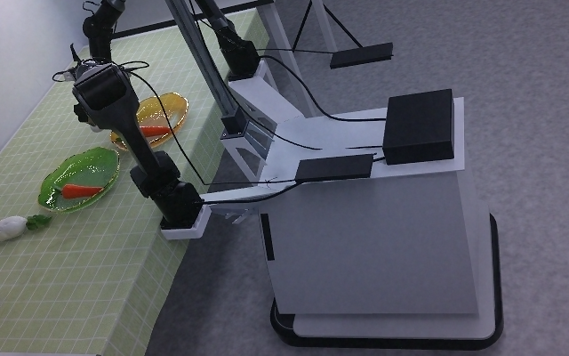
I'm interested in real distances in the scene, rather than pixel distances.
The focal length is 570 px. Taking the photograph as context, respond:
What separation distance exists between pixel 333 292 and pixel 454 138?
58.9 centimetres

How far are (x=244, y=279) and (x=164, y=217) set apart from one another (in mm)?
881

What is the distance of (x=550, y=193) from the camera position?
6.534 ft

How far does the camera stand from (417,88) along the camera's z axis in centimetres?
266.7

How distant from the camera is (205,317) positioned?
210.5 cm

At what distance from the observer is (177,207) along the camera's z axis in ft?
4.302

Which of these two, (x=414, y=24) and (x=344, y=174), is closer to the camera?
(x=344, y=174)

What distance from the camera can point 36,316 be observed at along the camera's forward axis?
1283 millimetres

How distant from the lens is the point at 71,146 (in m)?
1.787

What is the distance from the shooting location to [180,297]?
221.7 cm

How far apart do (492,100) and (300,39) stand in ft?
4.305

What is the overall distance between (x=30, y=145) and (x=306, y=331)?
3.534 feet

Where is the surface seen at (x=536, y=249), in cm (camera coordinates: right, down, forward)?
(81.4, 23.1, 185.2)

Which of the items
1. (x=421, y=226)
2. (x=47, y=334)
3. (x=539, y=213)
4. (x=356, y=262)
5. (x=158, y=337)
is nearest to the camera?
(x=47, y=334)

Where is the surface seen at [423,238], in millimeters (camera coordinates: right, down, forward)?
(360, 158, 1484)

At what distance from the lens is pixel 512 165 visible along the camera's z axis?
214.2 centimetres

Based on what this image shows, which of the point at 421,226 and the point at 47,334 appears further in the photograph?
the point at 421,226
